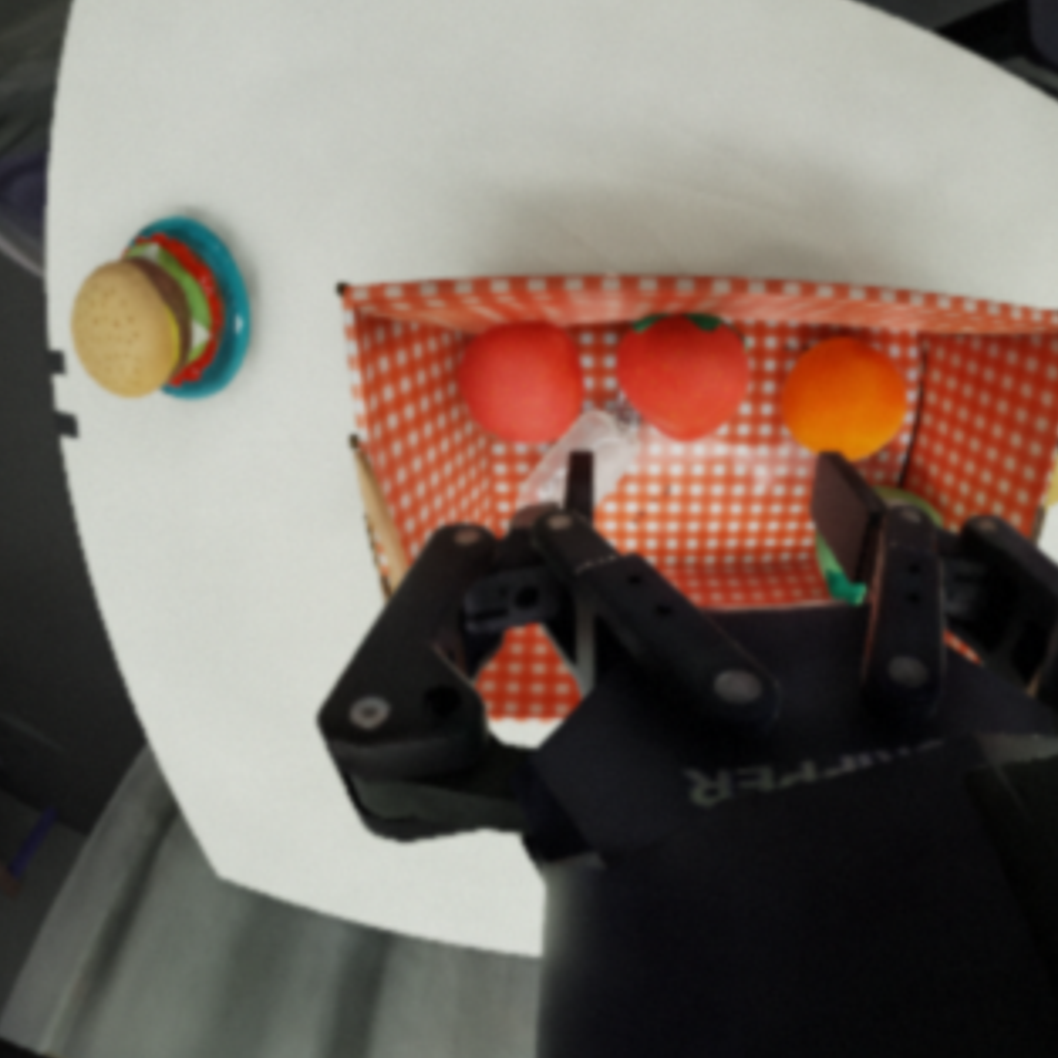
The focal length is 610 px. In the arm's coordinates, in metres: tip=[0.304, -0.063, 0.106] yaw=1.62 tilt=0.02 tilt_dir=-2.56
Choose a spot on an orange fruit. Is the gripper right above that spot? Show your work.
Orange fruit: at (827, 395)
Going straight down, the gripper lands at: (681, 411)
Offset right in the picture: about 0.061 m
Offset up in the picture: about 0.003 m
Picture right, in the arm's axes = (cos(yaw), sin(yaw)) = (cos(1.62), sin(1.62)) = (-0.049, 0.999)
Picture up, in the arm's axes = (-sin(yaw), cos(yaw)) = (-0.999, -0.049)
Move = offset right * picture right + offset up * picture up = 0.061 * (-0.049, 0.999) + 0.003 * (-0.999, -0.049) = (-0.006, 0.061) m
New position = tip + move = (0.304, -0.063) + (-0.006, 0.061) = (0.298, -0.002) m
Length of the move = sqrt((-0.006)^2 + 0.061^2) = 0.061 m
Lined up (within 0.02 m)? 0.061 >= 0.02, so no
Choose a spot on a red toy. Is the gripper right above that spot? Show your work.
Red toy: at (662, 372)
Going straight down, the gripper lands at: (681, 411)
Offset right in the picture: about -0.008 m
Offset up in the picture: about 0.014 m
Picture right, in the arm's axes = (cos(yaw), sin(yaw)) = (cos(1.62), sin(1.62)) = (-0.049, 0.999)
Picture up, in the arm's axes = (-sin(yaw), cos(yaw)) = (-0.999, -0.049)
Move = offset right * picture right + offset up * picture up = -0.008 * (-0.049, 0.999) + 0.014 * (-0.999, -0.049) = (-0.014, -0.009) m
New position = tip + move = (0.304, -0.063) + (-0.014, -0.009) = (0.290, -0.072) m
Length of the move = sqrt((-0.014)^2 + (-0.009)^2) = 0.017 m
Lined up (within 0.02 m)? 0.017 < 0.02, so yes
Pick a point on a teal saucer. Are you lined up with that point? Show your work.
Teal saucer: at (237, 304)
Going straight down, the gripper lands at: (681, 411)
Offset right in the picture: about -0.208 m
Offset up in the picture: about 0.041 m
Picture right, in the arm's axes = (cos(yaw), sin(yaw)) = (cos(1.62), sin(1.62)) = (-0.049, 0.999)
Picture up, in the arm's axes = (-sin(yaw), cos(yaw)) = (-0.999, -0.049)
Move = offset right * picture right + offset up * picture up = -0.208 * (-0.049, 0.999) + 0.041 * (-0.999, -0.049) = (-0.031, -0.210) m
New position = tip + move = (0.304, -0.063) + (-0.031, -0.210) = (0.273, -0.273) m
Length of the move = sqrt((-0.031)^2 + (-0.210)^2) = 0.212 m
Lined up (within 0.02 m)? 0.212 >= 0.02, so no
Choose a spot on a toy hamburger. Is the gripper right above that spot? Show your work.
Toy hamburger: at (163, 288)
Going straight down, the gripper lands at: (681, 411)
Offset right in the picture: about -0.227 m
Offset up in the picture: about 0.057 m
Picture right, in the arm's axes = (cos(yaw), sin(yaw)) = (cos(1.62), sin(1.62)) = (-0.049, 0.999)
Picture up, in the arm's axes = (-sin(yaw), cos(yaw)) = (-0.999, -0.049)
Move = offset right * picture right + offset up * picture up = -0.227 * (-0.049, 0.999) + 0.057 * (-0.999, -0.049) = (-0.046, -0.230) m
New position = tip + move = (0.304, -0.063) + (-0.046, -0.230) = (0.258, -0.293) m
Length of the move = sqrt((-0.046)^2 + (-0.230)^2) = 0.235 m
Lined up (within 0.02 m)? 0.235 >= 0.02, so no
